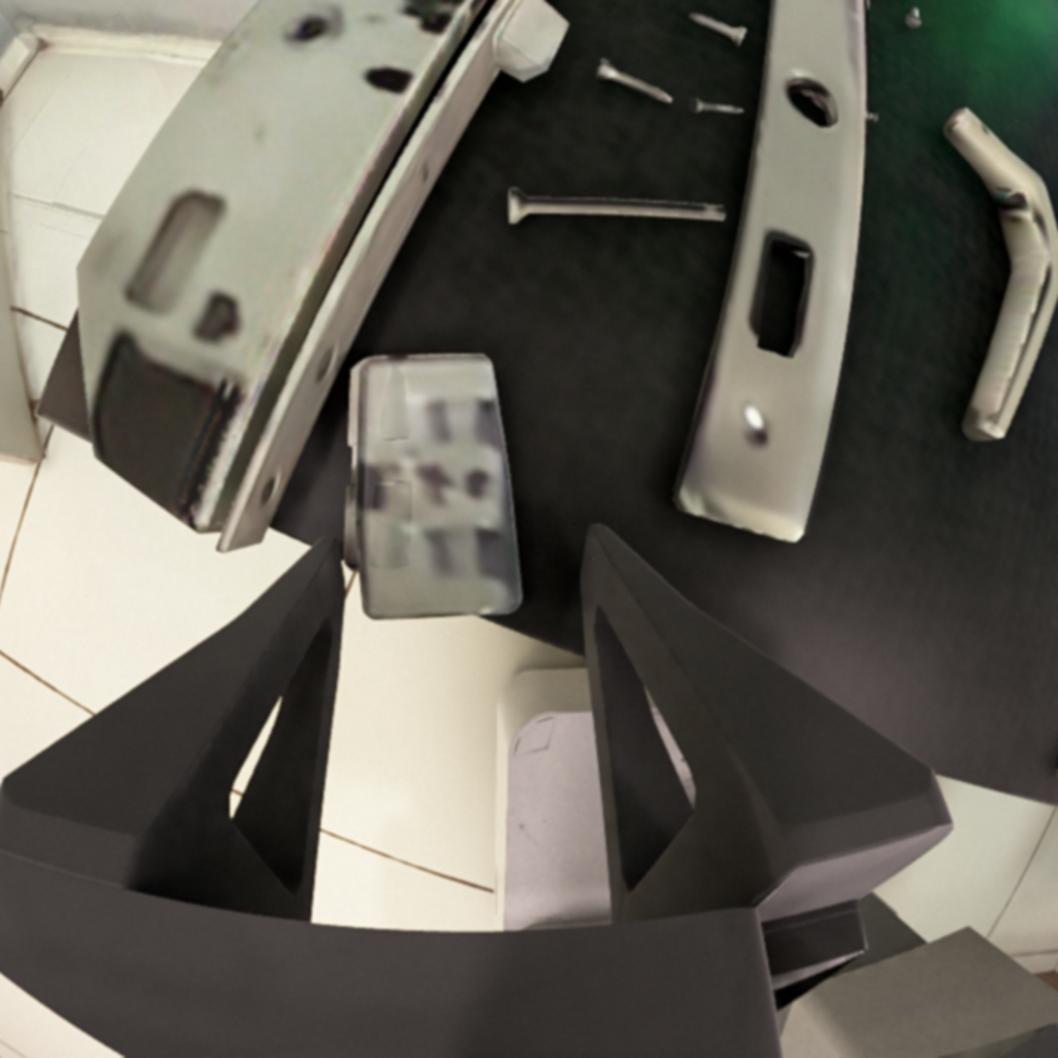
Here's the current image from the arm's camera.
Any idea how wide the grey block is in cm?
2.9
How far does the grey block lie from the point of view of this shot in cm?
10.9
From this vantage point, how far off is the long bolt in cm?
12.1
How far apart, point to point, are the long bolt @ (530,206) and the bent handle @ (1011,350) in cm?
12.9
